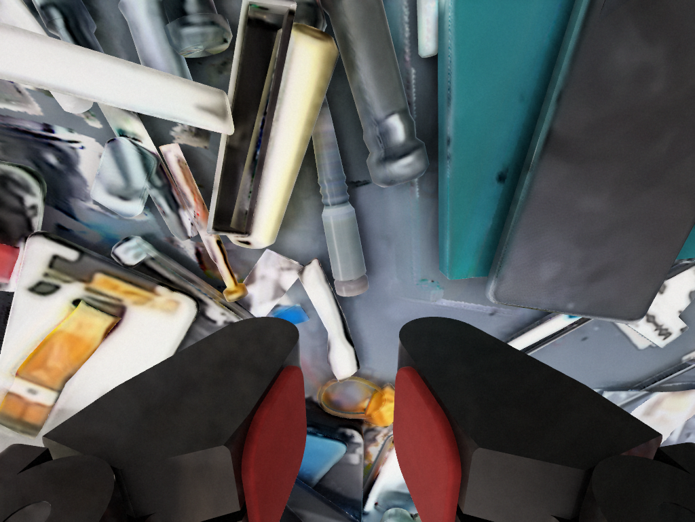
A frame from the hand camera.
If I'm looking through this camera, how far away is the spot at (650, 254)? 12.9cm.
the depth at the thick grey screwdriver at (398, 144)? 11.9cm.
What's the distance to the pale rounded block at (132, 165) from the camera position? 12.6cm.
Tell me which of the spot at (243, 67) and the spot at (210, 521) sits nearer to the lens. The spot at (210, 521).
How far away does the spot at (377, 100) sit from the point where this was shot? 11.4cm.
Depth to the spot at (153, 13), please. 10.9cm.
